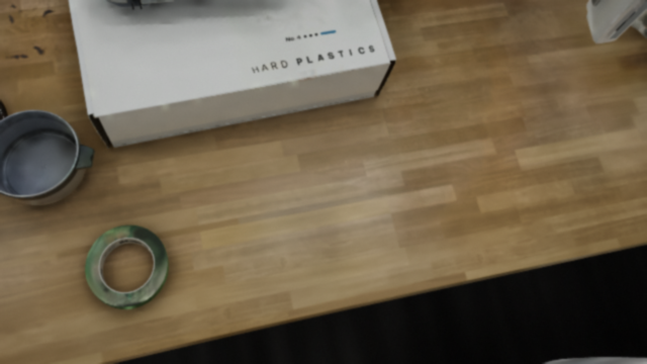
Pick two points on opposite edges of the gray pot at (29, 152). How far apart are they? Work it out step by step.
Real span ≈ 12.5 cm
Edges: (47, 111), (47, 203)
Span in the image = 203 − 111 = 92 px
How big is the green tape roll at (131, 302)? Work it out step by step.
Real span ≈ 11.1 cm
Edges: (126, 225), (126, 309)
Span in the image = 309 − 225 = 84 px
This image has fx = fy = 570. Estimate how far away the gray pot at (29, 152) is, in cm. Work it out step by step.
Depth = focal length × real span ÷ span in the image = 570 × 12.5 ÷ 92 = 77.4 cm
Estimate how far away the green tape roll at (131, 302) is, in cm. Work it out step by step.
Depth = focal length × real span ÷ span in the image = 570 × 11.1 ÷ 84 = 75.3 cm
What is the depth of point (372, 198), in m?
0.865
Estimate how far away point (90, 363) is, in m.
0.742
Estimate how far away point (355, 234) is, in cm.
84.4
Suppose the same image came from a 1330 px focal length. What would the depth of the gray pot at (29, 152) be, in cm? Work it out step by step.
Depth = focal length × real span ÷ span in the image = 1330 × 12.5 ÷ 92 = 180.7 cm
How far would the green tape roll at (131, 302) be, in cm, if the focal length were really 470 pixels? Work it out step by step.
Depth = focal length × real span ÷ span in the image = 470 × 11.1 ÷ 84 = 62.1 cm
